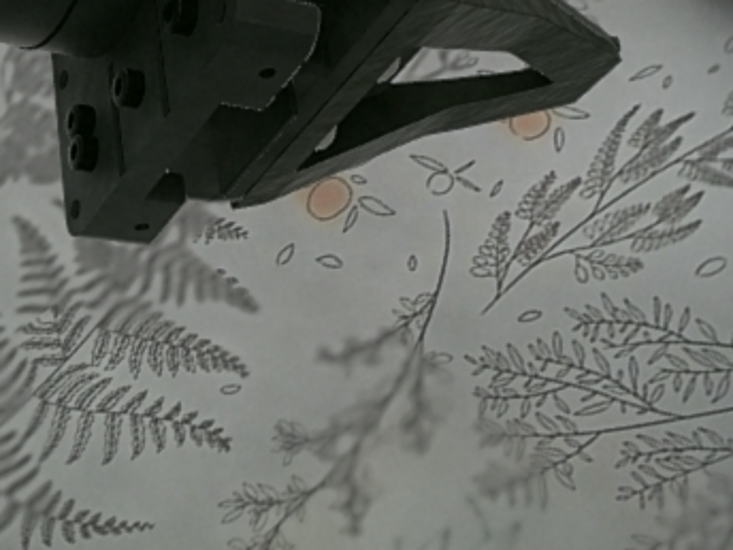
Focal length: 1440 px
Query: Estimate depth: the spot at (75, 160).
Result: 230 mm
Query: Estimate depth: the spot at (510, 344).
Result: 370 mm
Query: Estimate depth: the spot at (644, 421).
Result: 359 mm
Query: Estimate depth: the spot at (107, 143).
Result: 228 mm
